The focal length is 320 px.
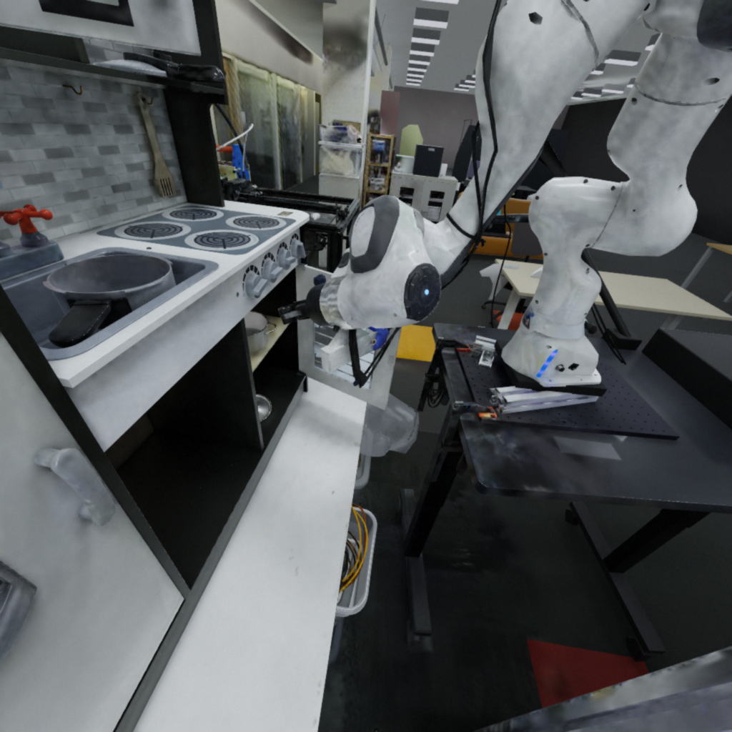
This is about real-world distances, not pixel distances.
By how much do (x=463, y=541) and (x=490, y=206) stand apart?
1.59 metres

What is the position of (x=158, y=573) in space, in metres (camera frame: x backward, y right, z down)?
(-0.428, -0.276, 0.276)

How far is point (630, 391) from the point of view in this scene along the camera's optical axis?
0.83 m

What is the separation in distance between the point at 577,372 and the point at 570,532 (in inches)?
54.02

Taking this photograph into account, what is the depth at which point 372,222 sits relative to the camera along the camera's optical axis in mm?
415

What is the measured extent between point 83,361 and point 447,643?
61.54 inches

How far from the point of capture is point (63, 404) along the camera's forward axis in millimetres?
262

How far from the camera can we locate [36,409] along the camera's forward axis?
0.24 meters

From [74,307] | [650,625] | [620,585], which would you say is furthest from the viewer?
[620,585]

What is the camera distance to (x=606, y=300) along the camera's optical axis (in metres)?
1.05

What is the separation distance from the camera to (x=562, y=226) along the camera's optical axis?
0.58 metres

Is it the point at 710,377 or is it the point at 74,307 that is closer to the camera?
the point at 74,307

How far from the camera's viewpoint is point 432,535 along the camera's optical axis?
1582mm

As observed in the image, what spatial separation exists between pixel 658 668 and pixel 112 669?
1866 millimetres

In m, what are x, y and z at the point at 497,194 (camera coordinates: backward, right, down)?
(-0.429, 0.176, -0.228)

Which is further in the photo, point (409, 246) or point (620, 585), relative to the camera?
point (620, 585)

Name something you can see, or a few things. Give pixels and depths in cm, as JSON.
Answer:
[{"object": "yellow cable", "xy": [353, 577], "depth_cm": 81.7}, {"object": "brown wooden spatula", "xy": [165, 180], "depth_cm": 65.5}]

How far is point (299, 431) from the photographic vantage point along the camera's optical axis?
90.4cm
